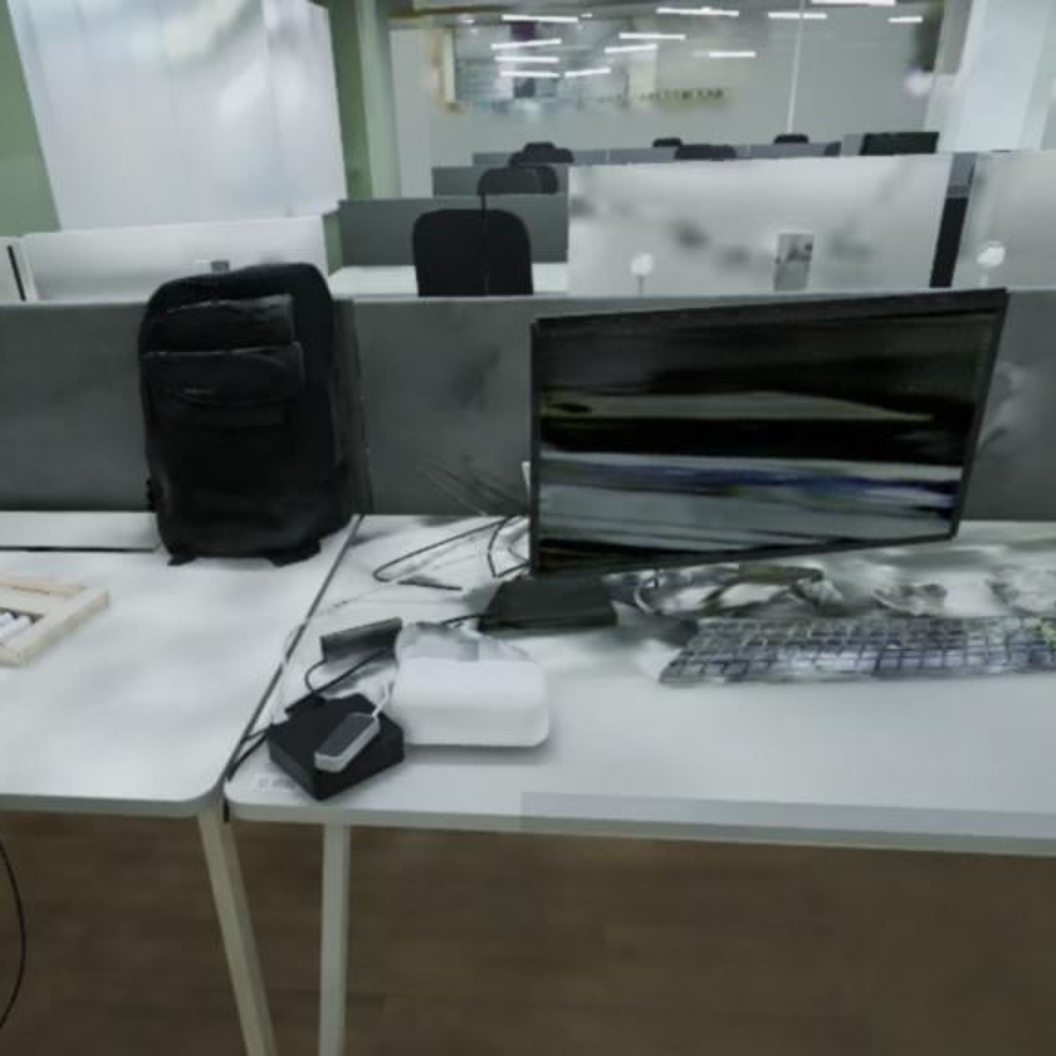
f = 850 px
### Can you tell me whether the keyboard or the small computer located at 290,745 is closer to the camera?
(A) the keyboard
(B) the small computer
B

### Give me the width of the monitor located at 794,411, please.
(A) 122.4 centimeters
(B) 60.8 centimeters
B

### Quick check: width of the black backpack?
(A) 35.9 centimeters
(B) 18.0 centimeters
A

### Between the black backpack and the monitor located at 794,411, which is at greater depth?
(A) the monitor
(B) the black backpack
B

